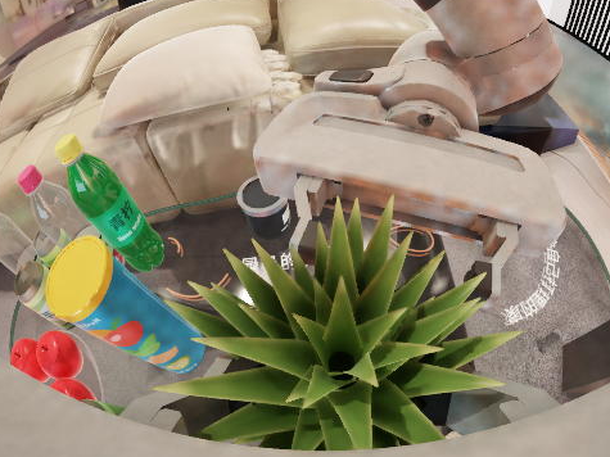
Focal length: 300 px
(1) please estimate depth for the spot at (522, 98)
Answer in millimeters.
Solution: The depth is 182 millimeters.
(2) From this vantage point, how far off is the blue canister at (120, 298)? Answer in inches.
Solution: That's 8 inches.
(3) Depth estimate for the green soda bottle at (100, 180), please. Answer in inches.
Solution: 11 inches or so.
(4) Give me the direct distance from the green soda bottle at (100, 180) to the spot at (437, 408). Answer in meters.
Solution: Around 0.35 meters, point to point.
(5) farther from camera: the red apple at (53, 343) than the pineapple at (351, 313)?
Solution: yep
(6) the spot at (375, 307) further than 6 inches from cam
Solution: nope
